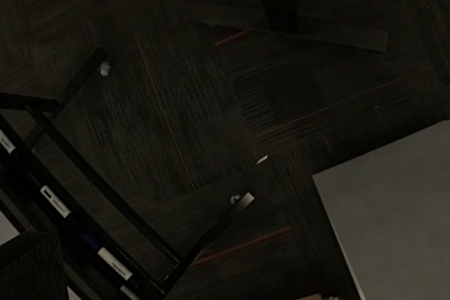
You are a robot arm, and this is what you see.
The gripper's remaining advance to be level with the point at (425, 297) is 8 in.
Lining the jaws up with the point at (425, 297) requires a translation of 4 in right and 4 in down.
